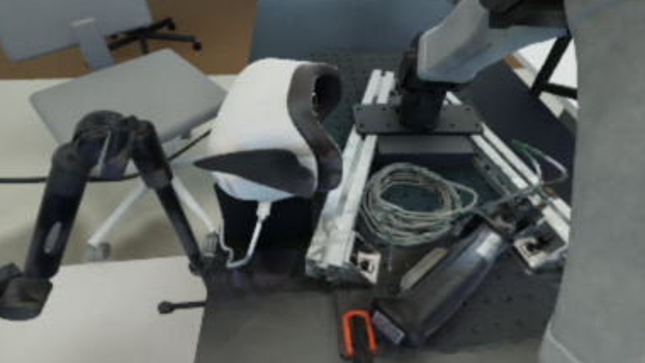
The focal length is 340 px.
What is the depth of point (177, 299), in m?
1.076
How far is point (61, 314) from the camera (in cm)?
102.7
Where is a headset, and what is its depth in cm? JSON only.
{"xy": [274, 160], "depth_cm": 28.0}
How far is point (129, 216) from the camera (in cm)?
128.7
